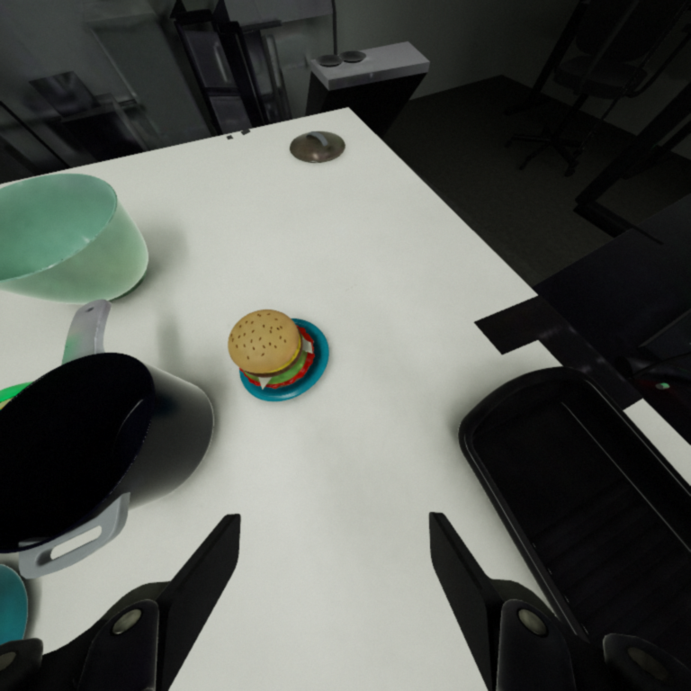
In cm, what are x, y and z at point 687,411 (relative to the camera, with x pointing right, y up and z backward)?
(43.0, -8.3, -25.2)

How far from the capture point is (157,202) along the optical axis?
356mm

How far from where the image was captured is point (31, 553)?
11.1 cm

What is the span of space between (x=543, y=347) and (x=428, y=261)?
0.593 feet

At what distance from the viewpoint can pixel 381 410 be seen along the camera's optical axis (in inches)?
8.50

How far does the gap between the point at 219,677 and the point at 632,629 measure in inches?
12.14

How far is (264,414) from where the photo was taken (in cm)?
21.6

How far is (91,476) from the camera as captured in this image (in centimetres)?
18.1

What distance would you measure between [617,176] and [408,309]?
19.71 inches

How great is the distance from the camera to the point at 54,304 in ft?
0.90

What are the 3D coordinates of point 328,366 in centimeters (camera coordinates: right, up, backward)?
(-2.0, -2.5, -23.6)

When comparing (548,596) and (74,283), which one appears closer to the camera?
(548,596)

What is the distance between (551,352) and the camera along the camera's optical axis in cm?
24.0

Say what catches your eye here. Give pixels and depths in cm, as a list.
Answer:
- round pot lid (305, 152): 40.0 cm
- black saucepan (59, 429): 16.9 cm
- toy hamburger (266, 346): 17.3 cm

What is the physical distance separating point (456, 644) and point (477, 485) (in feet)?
0.35

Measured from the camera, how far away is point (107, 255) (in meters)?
0.22

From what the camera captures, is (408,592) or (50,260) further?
(50,260)

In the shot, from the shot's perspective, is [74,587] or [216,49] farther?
[216,49]
